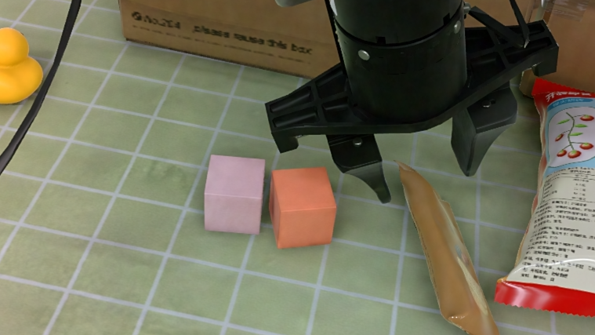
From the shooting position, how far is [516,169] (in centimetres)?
54.4

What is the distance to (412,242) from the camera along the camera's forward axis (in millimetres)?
487

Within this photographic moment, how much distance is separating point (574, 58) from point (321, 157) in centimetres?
20.5

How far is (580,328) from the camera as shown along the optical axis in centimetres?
45.0

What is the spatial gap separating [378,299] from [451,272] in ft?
0.181

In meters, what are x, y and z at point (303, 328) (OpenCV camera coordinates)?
(0.004, 0.093, 0.435)

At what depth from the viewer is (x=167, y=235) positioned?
1.555ft

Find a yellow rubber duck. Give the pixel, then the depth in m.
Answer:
(8, 54), 0.535 m

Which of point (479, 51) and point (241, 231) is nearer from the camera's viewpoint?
point (479, 51)

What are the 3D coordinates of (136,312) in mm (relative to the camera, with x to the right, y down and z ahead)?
(-93, 84, 433)

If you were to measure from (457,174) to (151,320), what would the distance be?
0.238m

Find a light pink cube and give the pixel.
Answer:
(227, 183)

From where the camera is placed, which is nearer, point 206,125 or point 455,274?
point 455,274

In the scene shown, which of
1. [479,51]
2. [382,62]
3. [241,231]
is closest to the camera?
[382,62]

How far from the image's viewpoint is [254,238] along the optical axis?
47.9cm

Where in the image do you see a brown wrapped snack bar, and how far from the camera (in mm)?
(438,215), 452 mm

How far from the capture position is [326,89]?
38.4cm

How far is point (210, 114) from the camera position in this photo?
1.831 feet

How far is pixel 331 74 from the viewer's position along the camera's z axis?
0.385 m

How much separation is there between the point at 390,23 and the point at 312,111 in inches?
3.25

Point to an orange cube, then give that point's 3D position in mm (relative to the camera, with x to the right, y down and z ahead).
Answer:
(308,197), at (7, 18, 458)
